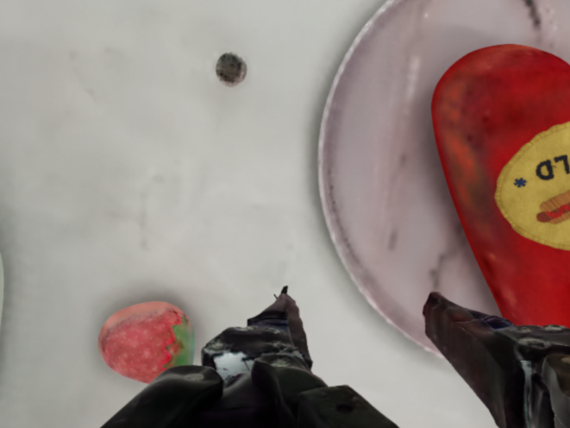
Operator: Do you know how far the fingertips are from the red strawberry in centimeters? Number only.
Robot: 14.9
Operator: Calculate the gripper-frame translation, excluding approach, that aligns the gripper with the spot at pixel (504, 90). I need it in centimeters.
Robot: right 7.8, then up 9.1
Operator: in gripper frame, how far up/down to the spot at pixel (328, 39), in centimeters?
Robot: up 13.5
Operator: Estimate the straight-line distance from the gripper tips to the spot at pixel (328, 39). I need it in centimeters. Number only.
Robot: 18.7
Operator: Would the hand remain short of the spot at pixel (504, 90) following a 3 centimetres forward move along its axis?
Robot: yes
